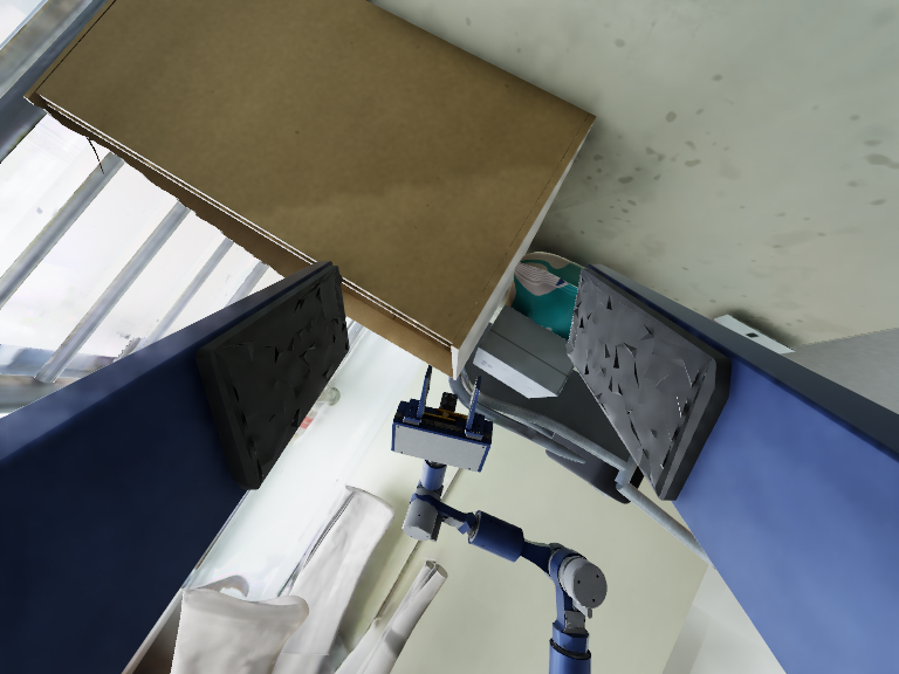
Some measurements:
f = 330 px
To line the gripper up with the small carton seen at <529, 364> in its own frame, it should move 45 mm to the right and 70 mm down.
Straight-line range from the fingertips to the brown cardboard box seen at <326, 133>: 94 mm.
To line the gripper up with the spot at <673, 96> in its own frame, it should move 70 mm to the right and 58 mm up.
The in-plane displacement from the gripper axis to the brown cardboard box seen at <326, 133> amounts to 52 mm to the left and 50 mm up.
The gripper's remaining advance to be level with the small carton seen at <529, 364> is 95 mm.
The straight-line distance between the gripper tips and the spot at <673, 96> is 102 mm.
